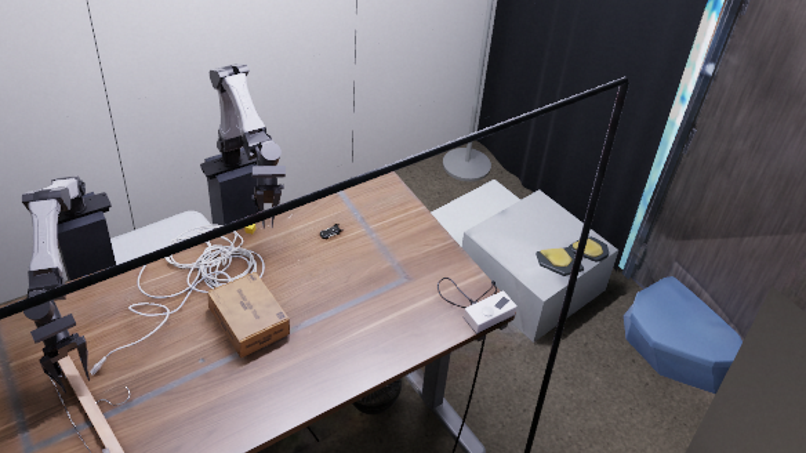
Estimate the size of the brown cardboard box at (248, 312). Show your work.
True size ~ 21.4 cm
Edge pixels: (229, 281), (268, 345)
Apparent size = sqrt((268 - 229)**2 + (345 - 281)**2) = 75 px
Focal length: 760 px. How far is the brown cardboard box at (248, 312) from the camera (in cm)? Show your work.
Depth = focal length * true size / apparent size = 760 * 21.4 / 75 = 216.9 cm
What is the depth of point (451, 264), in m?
2.333
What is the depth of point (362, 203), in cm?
250.7
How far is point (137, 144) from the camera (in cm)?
302.2
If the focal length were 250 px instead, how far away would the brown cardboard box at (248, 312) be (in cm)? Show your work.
Depth = focal length * true size / apparent size = 250 * 21.4 / 75 = 71.3 cm
